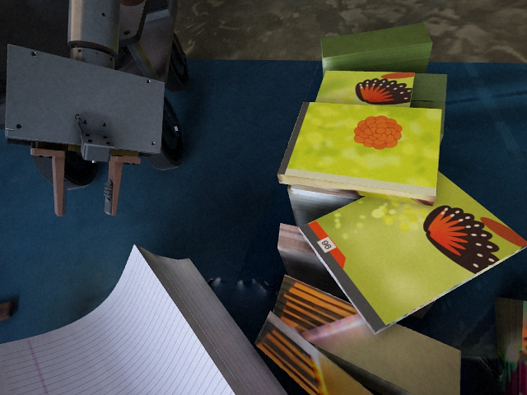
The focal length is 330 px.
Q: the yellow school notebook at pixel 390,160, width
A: roughly 226 millimeters
